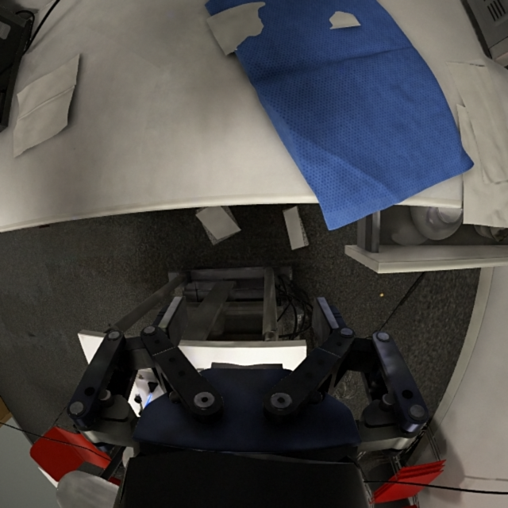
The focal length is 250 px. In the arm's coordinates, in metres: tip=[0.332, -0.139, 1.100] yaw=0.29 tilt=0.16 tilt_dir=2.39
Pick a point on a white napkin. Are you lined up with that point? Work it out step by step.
White napkin: at (486, 132)
Where the gripper would land: (270, 219)
Gap right in the picture ≈ 0.353 m
Gap up in the picture ≈ 0.204 m
Picture right, in the arm's axes = (cos(yaw), sin(yaw)) = (cos(0.29), sin(0.29)) = (0.958, 0.286)
Picture up, in the arm's axes = (-sin(yaw), cos(yaw)) = (-0.286, 0.958)
Move = gap right × picture right + gap up × picture up = 0.353 × (0.958, 0.286) + 0.204 × (-0.286, 0.958) = (0.280, 0.296) m
Goal = tip + move = (0.332, -0.139) + (0.280, 0.296) = (0.612, 0.157) m
Length of the move = √(0.280² + 0.296²) = 0.407 m
Lined up (within 0.02 m)? 0.407 ≥ 0.02, so no
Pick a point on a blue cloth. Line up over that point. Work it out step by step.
Blue cloth: at (336, 86)
Where the gripper would land: (270, 219)
Gap right in the picture ≈ 0.094 m
Gap up in the picture ≈ 0.218 m
Picture right, in the arm's axes = (cos(yaw), sin(yaw)) = (cos(0.29), sin(0.29)) = (0.958, 0.286)
Picture up, in the arm's axes = (-sin(yaw), cos(yaw)) = (-0.286, 0.958)
Move = gap right × picture right + gap up × picture up = 0.094 × (0.958, 0.286) + 0.218 × (-0.286, 0.958) = (0.028, 0.236) m
Goal = tip + move = (0.332, -0.139) + (0.028, 0.236) = (0.360, 0.097) m
Length of the move = √(0.028² + 0.236²) = 0.238 m
Lined up before moving (within 0.02 m)? 0.238 ≥ 0.02, so no
